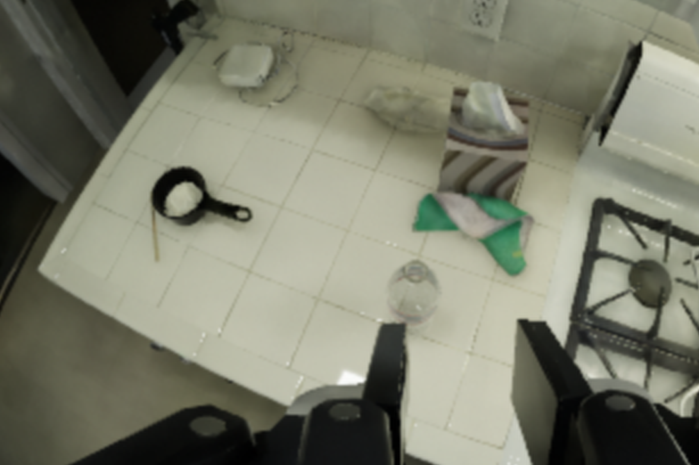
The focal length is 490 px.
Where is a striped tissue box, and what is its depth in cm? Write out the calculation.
Position in the image: (477, 153)
Edges: (444, 139), (527, 151)
Size in pixels = √((527 - 444)² + (151 - 139)²) = 84 px
Real size ≈ 11.2 cm
Distance = focal length · real size / size in pixels = 490 · 11.2 / 84 = 65.3 cm
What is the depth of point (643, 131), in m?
0.640
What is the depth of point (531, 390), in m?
0.090
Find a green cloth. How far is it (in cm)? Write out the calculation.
Position in the image: (479, 217)
Edges: (421, 198), (525, 247)
Size in pixels = √((525 - 421)² + (247 - 198)²) = 115 px
Real size ≈ 17.1 cm
Distance = focal length · real size / size in pixels = 490 · 17.1 / 115 = 72.9 cm
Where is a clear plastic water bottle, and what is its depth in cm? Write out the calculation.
Position in the image: (404, 304)
Edges: (387, 299), (439, 299)
Size in pixels = 439 - 387 = 52 px
Real size ≈ 5.6 cm
Distance = focal length · real size / size in pixels = 490 · 5.6 / 52 = 52.8 cm
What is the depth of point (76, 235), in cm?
67.4
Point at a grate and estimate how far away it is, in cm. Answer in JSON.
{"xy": [597, 210], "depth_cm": 76.0}
